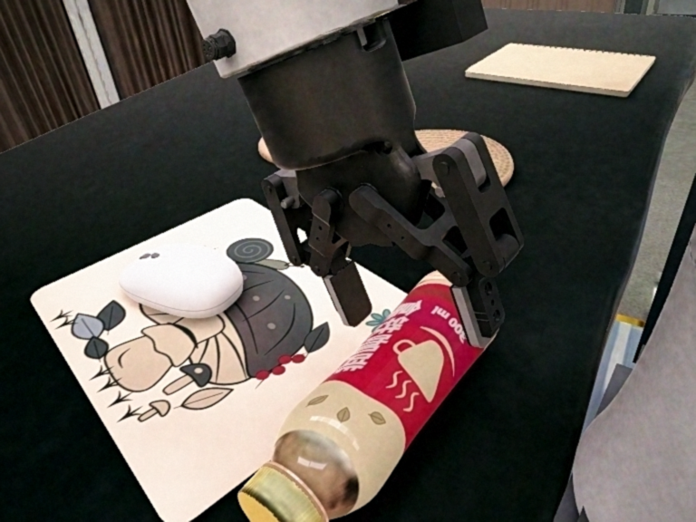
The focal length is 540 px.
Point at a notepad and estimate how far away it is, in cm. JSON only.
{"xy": [613, 71], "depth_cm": 72.1}
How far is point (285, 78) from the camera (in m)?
0.223
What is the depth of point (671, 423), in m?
0.198
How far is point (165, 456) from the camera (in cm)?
29.9
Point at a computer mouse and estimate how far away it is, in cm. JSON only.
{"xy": [189, 265], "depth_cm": 39.1}
